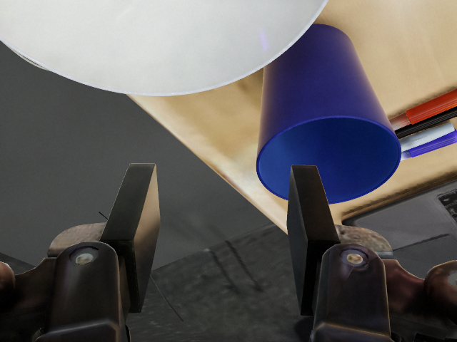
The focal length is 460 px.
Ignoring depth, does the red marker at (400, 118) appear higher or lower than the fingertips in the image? Higher.
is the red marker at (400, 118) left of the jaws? No.
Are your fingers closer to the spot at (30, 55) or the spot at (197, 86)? The spot at (197, 86).
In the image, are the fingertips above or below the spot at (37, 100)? Below.
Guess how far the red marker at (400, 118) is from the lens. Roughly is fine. ~14 in.
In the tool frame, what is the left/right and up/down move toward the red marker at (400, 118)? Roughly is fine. Right: 5 in / down: 3 in.
